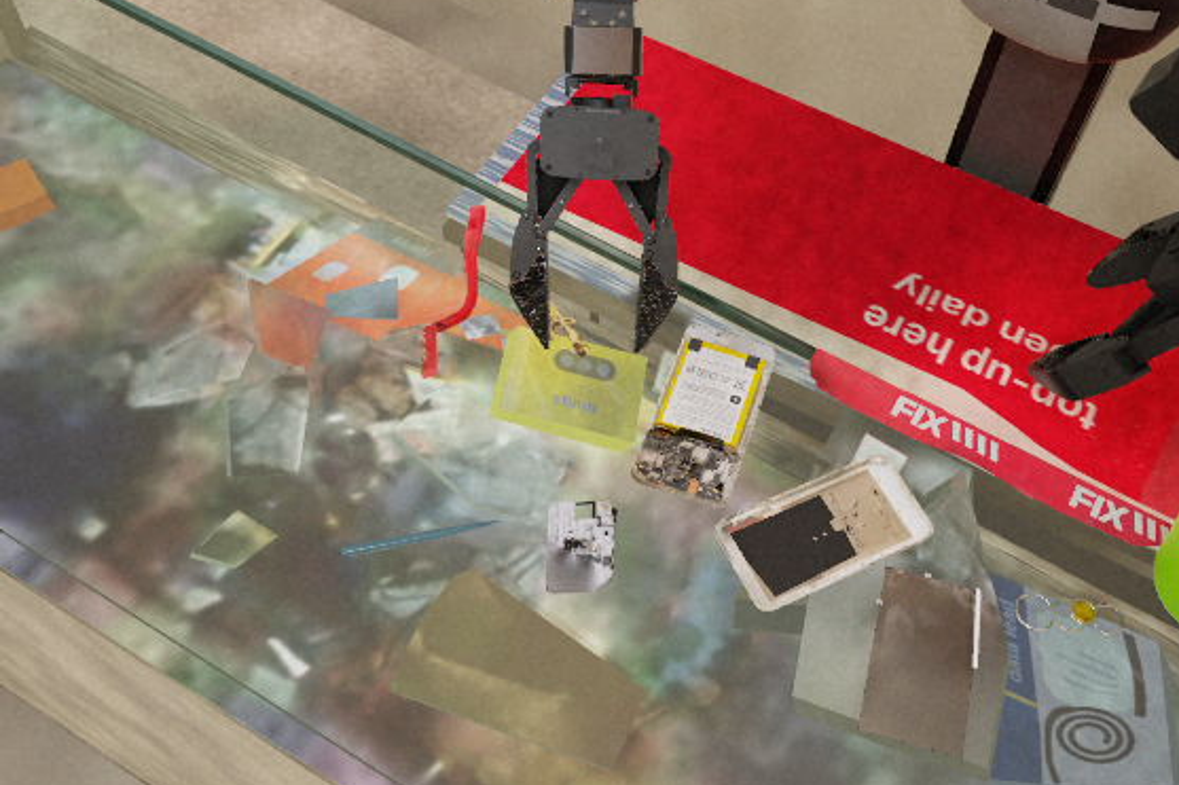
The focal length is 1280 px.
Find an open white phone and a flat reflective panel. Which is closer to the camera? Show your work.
Open white phone: at (714, 409), depth ≈ 101.4 cm
Flat reflective panel: at (926, 676), depth ≈ 91.3 cm
Compare the depths: 91.3 < 101.4
Closer: flat reflective panel
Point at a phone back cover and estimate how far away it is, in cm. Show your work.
Location: (788, 559)
Edges: (803, 484), (845, 577)
Apparent size = √((845 − 803)² + (577 − 484)²) = 102 px
Actual size ≈ 8.0 cm
Depth = focal length × actual size ÷ apparent size = 1280 × 8.0 ÷ 102 = 100.4 cm
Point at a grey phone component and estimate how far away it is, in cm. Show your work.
Location: (576, 540)
Edges: (546, 548), (613, 548)
Apparent size = 613 − 546 = 67 px
Actual size ≈ 4.9 cm
Depth = focal length × actual size ÷ apparent size = 1280 × 4.9 ÷ 67 = 93.6 cm
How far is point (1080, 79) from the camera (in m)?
1.511
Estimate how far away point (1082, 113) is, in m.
1.546
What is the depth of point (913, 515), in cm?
98.4
